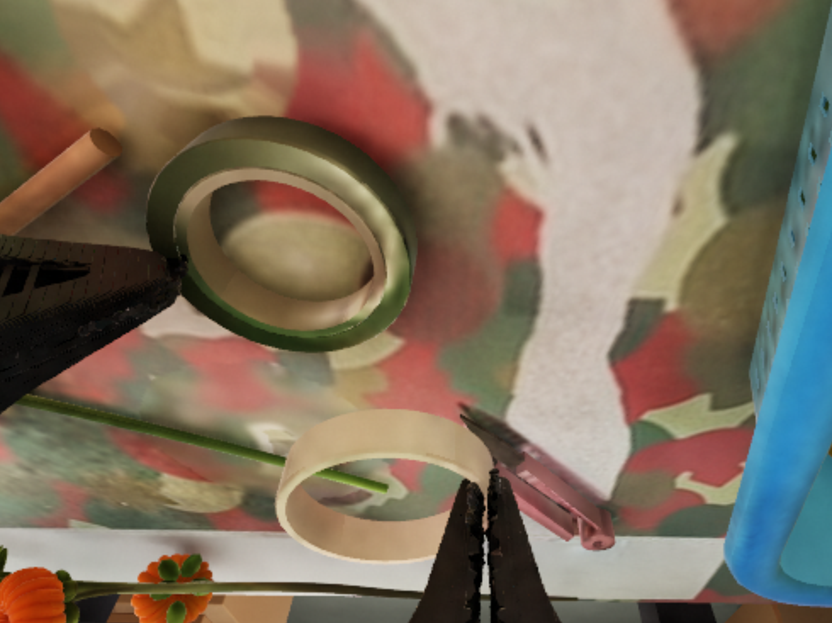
Distance, please: fingertips to the green tape roll at x=260, y=145. Answer: Around 9.0 cm to the green tape roll at x=260, y=145.
Hey, is the hand aimed at the wooden stick at x=29, y=204 to within about 5 cm? Answer: No.
How far forward must the end effector still travel before its fingertips draw level with the thin green stick at x=28, y=399? Answer: 4.8 cm from the fingertips.
